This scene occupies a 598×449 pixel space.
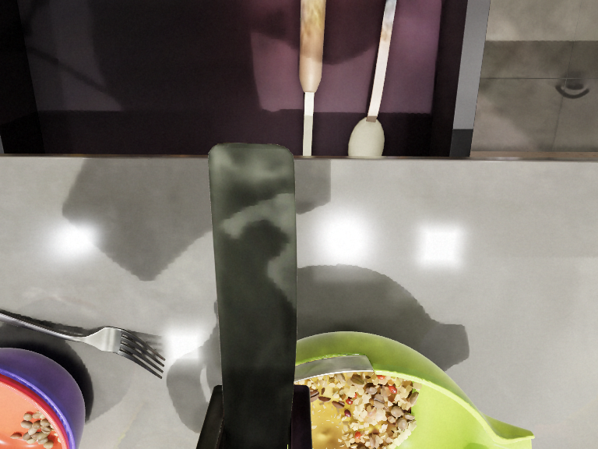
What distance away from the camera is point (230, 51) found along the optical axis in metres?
0.332

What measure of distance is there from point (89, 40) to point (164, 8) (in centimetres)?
8.4

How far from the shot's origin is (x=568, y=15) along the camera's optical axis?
101.8cm

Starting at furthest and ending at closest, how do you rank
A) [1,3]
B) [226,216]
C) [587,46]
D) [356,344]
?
[587,46] → [1,3] → [356,344] → [226,216]

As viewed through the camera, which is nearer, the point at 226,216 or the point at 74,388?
the point at 226,216

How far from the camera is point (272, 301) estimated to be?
0.279 feet

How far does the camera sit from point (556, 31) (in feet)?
3.377

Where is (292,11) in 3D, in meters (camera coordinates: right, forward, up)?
(-0.006, 0.322, 0.209)

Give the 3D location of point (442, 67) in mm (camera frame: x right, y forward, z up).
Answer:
(141, 322, 154)

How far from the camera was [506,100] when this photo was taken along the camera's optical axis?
1.082 meters

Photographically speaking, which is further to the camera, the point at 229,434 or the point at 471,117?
the point at 471,117

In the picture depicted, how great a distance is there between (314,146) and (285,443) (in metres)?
0.294

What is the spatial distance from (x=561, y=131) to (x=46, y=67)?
1382mm

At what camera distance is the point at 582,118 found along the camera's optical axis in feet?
3.585

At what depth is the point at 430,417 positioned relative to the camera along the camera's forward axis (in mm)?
264

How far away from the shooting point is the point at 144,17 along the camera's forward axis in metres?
0.325

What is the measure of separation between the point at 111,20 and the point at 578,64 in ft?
4.394

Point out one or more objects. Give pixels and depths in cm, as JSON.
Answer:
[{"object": "silver fork", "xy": [98, 341], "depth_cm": 27.6}, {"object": "wooden-handled utensil", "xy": [314, 65], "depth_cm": 31.3}, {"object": "spoon", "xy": [365, 134], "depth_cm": 34.3}, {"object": "bowl", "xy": [50, 384], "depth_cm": 25.0}]
